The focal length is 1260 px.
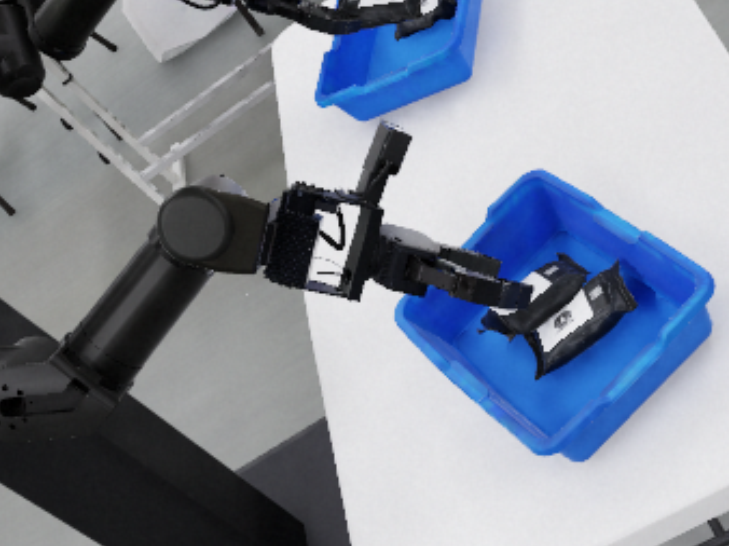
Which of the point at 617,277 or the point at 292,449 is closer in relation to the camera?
the point at 617,277

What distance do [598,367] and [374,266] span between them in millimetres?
258

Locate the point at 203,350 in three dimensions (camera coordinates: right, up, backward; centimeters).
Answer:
(-39.3, -19.1, -308.7)

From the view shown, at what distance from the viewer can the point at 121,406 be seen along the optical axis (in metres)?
1.838

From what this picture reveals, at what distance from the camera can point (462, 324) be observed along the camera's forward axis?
1.433 m

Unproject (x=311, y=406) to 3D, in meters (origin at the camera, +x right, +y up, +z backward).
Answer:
(-0.115, -0.291, -2.730)

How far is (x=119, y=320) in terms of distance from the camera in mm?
1229

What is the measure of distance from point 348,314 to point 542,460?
403mm

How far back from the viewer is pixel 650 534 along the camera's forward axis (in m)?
1.151

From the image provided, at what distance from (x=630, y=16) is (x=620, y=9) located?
0.026m

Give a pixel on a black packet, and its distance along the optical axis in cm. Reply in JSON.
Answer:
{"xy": [570, 275], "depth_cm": 132.1}

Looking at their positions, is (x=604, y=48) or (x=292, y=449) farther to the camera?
(x=292, y=449)

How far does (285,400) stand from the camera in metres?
2.794

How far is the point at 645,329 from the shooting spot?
50.40 inches

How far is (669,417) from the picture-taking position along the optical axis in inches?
47.25

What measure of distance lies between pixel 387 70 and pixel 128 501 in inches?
28.82

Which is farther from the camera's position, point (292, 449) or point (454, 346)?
point (292, 449)

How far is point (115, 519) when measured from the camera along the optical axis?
184.5cm
